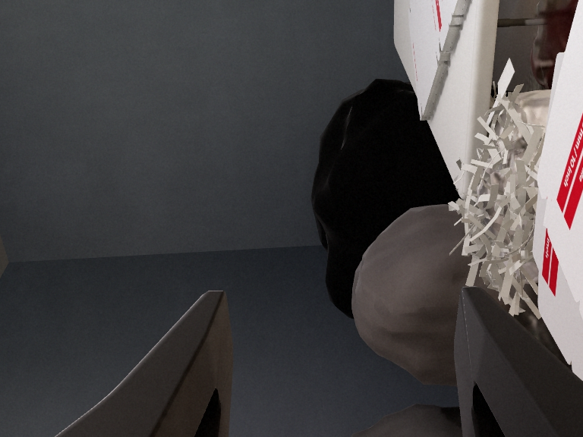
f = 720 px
Find the depth of point (577, 79). Give it in inches. Just the number. -> 25.9
What's the distance from my viewpoint to point (473, 259) in inches? Just the number. -> 62.3
Looking at this photo, what's the depth of the flat cardboard carton at (580, 39) in inches? Just the number. -> 25.5
What's the range from the camera to point (559, 187) in inches? Just the number. -> 28.3
How far off is point (485, 165) from whoever took this picture in inches? Just the number. -> 57.0
How far is the flat cardboard carton at (580, 39) away from point (474, 268) in inches? Just the number. -> 38.2
I wonder if point (560, 260) is further away from the camera than point (497, 259). -> Nope.
is the camera less than 100 inches away from point (474, 268) -> Yep.
